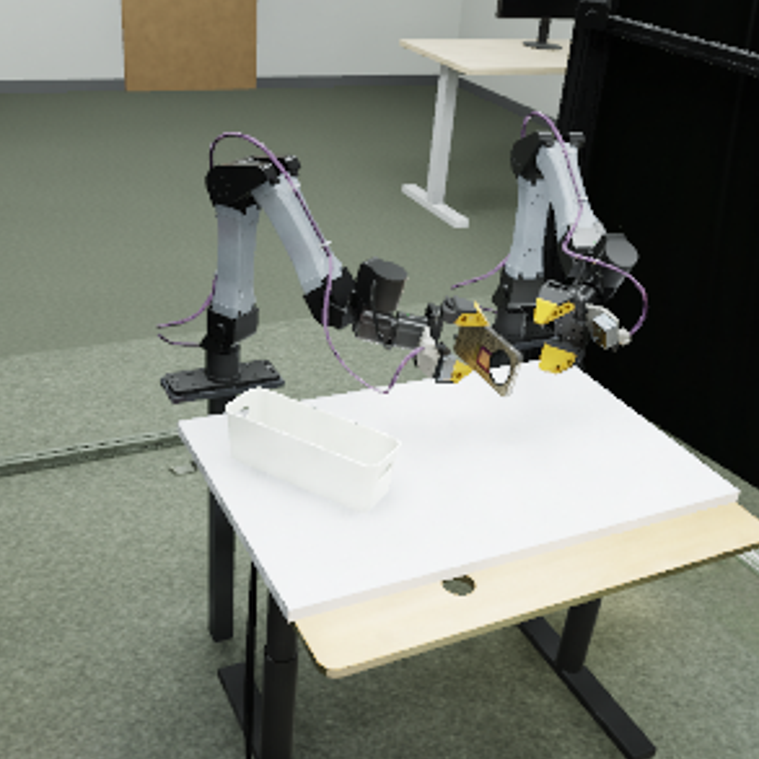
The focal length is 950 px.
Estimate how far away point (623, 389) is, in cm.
304.3
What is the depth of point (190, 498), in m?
2.493
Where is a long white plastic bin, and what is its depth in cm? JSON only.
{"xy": [306, 436], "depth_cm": 155.1}
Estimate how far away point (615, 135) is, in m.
2.779
